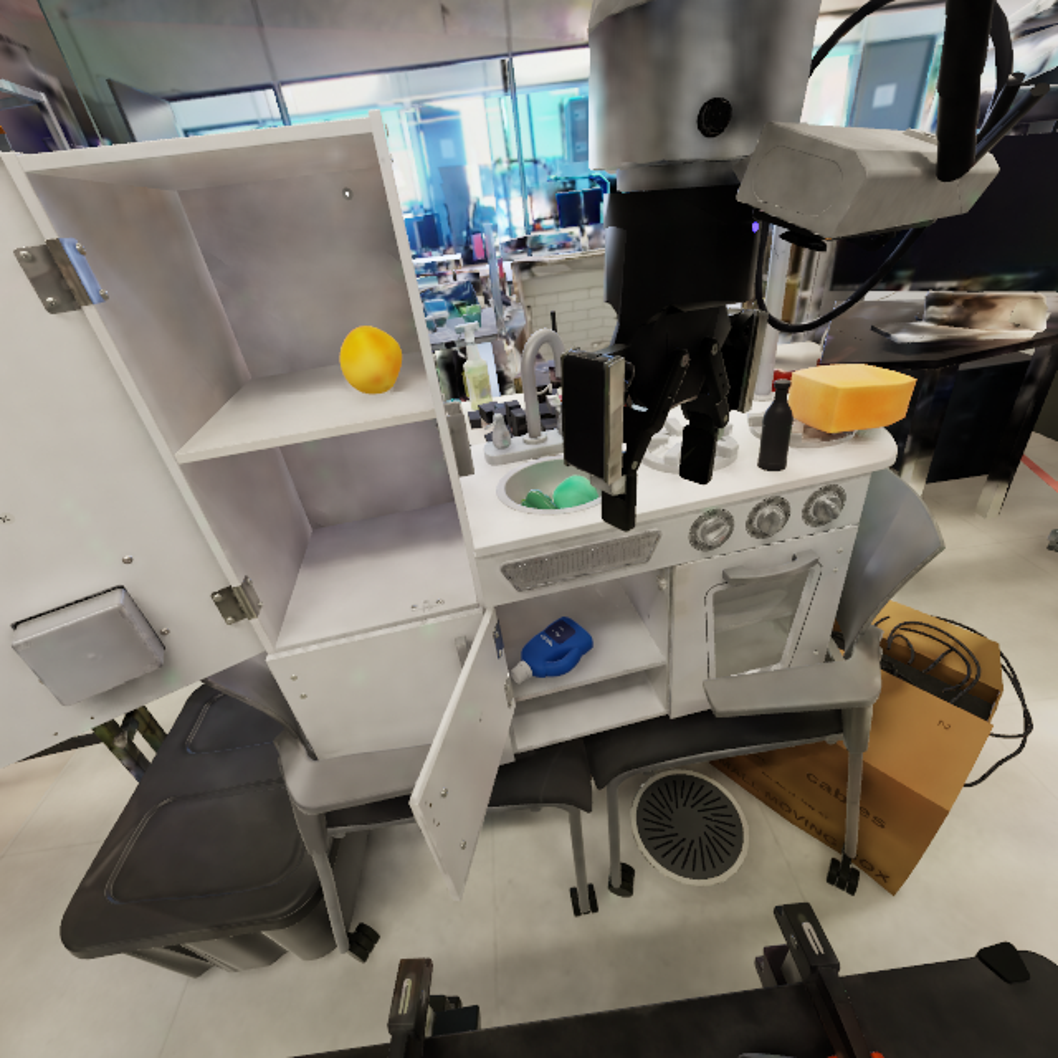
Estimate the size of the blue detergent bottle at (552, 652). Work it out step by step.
True size: about 9.9 cm
Opposite edges: (530, 670), (583, 629)
Apparent size = sqrt((583 - 530)^2 + (670 - 629)^2) = 67 px
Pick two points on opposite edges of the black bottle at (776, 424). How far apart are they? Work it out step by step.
True size: about 10.8 cm
Opposite edges: (771, 470), (783, 378)
Apparent size = sqrt((783 - 771)^2 + (470 - 378)^2) = 93 px
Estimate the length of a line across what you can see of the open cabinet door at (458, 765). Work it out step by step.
True size: about 24.8 cm
Opposite edges: (433, 857), (499, 620)
Apparent size = sqrt((499 - 433)^2 + (857 - 620)^2) = 246 px
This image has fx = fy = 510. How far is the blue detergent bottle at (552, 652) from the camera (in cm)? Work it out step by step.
Distance = focal length * true size / apparent size = 510 * 9.9 / 67 = 75.4 cm
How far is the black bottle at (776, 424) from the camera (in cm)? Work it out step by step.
Distance = focal length * true size / apparent size = 510 * 10.8 / 93 = 59.2 cm
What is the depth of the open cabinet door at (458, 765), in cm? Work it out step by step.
Distance = focal length * true size / apparent size = 510 * 24.8 / 246 = 51.4 cm
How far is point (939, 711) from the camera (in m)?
0.875
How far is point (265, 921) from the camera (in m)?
0.822
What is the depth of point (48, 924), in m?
1.115
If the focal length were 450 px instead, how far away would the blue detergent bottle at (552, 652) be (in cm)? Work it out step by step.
Distance = focal length * true size / apparent size = 450 * 9.9 / 67 = 66.5 cm
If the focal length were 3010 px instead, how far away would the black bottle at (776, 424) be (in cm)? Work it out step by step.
Distance = focal length * true size / apparent size = 3010 * 10.8 / 93 = 349.5 cm
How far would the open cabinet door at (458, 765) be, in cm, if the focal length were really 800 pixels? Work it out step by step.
Distance = focal length * true size / apparent size = 800 * 24.8 / 246 = 80.7 cm
